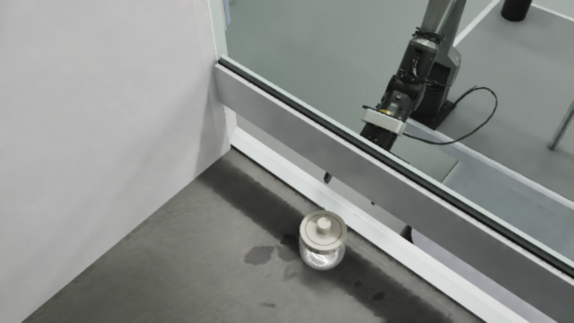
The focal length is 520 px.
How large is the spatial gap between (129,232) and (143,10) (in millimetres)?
429

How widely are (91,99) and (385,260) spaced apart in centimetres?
55.5

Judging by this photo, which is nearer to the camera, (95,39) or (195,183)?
(95,39)

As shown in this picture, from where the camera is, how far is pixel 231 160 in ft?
3.547

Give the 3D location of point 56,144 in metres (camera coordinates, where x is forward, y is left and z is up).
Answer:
(0.737, 0.324, 0.023)

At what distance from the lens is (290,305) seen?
878 mm

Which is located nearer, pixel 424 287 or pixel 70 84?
pixel 70 84

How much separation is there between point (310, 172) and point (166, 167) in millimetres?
1226

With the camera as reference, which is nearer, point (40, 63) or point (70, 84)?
point (40, 63)

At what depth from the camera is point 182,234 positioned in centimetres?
97.0

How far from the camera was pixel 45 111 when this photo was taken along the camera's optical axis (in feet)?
2.276

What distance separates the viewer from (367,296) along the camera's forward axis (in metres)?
0.886

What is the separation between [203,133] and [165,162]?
94mm

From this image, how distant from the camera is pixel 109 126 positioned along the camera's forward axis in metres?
0.799

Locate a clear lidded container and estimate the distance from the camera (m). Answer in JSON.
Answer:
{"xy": [323, 253], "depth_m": 0.859}

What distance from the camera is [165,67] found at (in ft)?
2.714

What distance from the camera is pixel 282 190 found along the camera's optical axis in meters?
1.030

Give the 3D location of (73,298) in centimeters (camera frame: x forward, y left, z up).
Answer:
(89.3, 36.3, -23.3)
